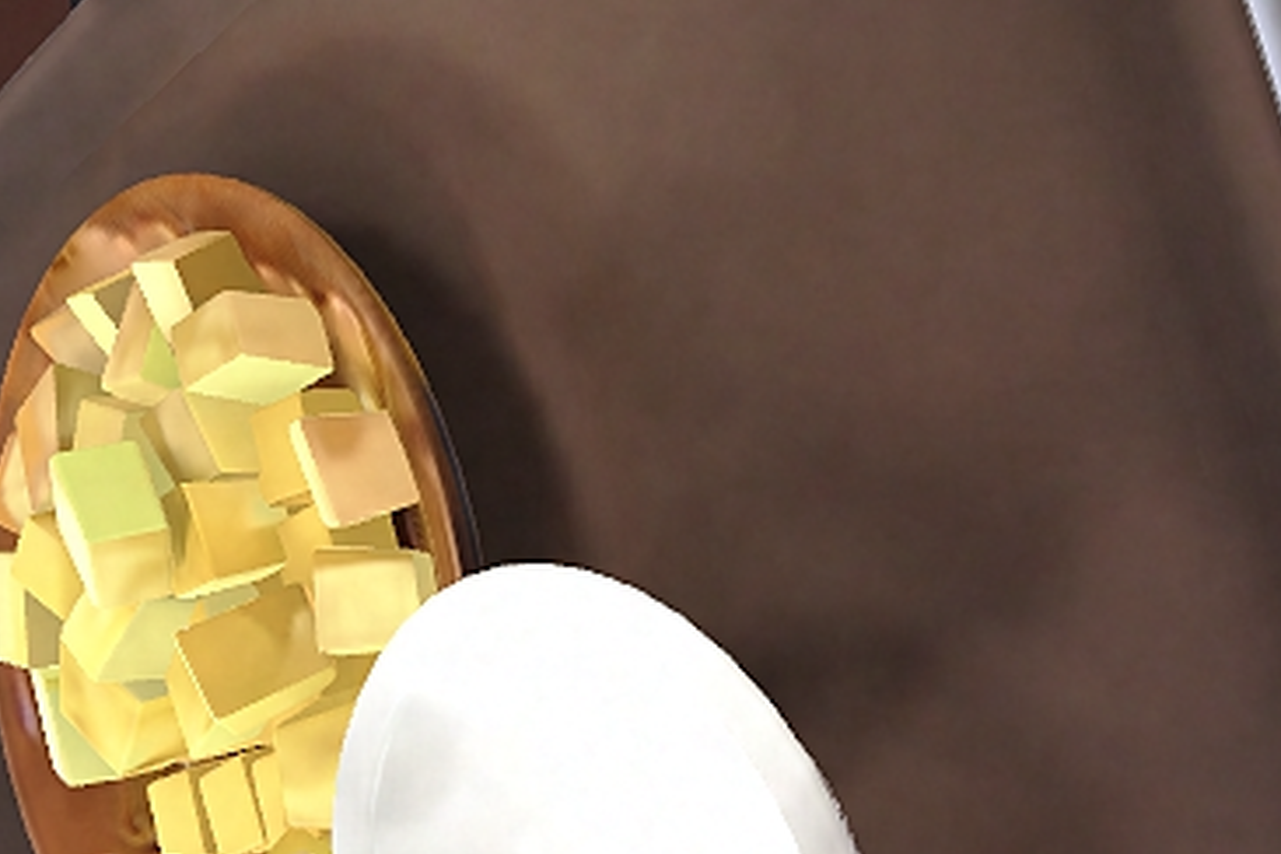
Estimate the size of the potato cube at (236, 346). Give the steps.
Actual span ≈ 3.0 cm
Endpoints: (171, 339), (331, 357)
Span in the image = √((331 - 171)² + (357 - 339)²) = 161 px
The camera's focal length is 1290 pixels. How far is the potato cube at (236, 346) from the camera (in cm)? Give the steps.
Depth = focal length × actual span / span in the image = 1290 × 3.0 / 161 = 24.0 cm
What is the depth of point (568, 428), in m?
0.241
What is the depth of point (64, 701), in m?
0.280
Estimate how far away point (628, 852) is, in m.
0.195
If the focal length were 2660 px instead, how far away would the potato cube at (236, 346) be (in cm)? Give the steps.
Depth = focal length × actual span / span in the image = 2660 × 3.0 / 161 = 49.6 cm
